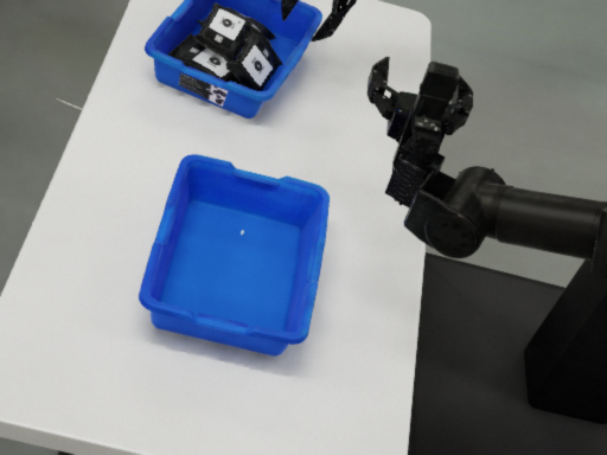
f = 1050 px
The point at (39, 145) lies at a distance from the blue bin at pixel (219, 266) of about 1.34 m.
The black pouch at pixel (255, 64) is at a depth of 1.88 m.
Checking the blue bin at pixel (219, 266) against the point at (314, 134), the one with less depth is the blue bin at pixel (219, 266).
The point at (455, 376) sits 2.00 m from the camera.
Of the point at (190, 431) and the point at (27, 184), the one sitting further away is the point at (27, 184).
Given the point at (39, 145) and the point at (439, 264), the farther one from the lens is the point at (39, 145).
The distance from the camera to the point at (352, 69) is 2.02 m.
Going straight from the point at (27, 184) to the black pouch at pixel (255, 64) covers 1.01 m.
